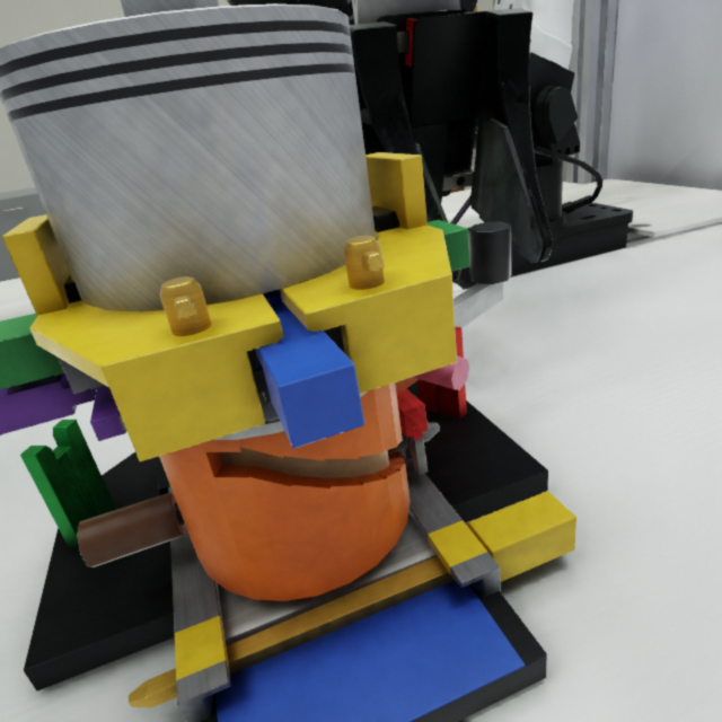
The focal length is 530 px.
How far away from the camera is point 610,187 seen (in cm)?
72.3

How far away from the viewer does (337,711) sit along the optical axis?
0.470 feet

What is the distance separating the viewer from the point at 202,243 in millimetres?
112

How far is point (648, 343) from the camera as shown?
1.074 ft

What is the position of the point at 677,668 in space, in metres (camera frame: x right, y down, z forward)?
(0.092, 0.089, 0.153)

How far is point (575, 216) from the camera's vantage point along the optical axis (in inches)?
20.63

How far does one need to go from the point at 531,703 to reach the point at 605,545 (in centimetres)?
6.8

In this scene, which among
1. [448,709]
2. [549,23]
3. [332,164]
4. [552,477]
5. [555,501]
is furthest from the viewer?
[549,23]

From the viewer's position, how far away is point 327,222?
0.124m

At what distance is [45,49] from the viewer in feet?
0.321

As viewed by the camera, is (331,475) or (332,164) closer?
(332,164)

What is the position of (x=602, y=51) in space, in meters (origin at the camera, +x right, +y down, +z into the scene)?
(0.328, -0.420, 0.712)

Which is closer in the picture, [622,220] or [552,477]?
[552,477]

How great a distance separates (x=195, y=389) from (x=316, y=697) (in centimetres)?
10.1

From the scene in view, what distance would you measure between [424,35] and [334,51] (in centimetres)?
17.5

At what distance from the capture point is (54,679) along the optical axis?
173 millimetres

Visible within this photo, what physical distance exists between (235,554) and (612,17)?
0.822 metres

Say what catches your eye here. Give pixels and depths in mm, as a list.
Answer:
- pin (119, 527): 172 mm
- yellow half-ring bracket (373, 311): 111 mm
- yellow bar (297, 631): 161 mm
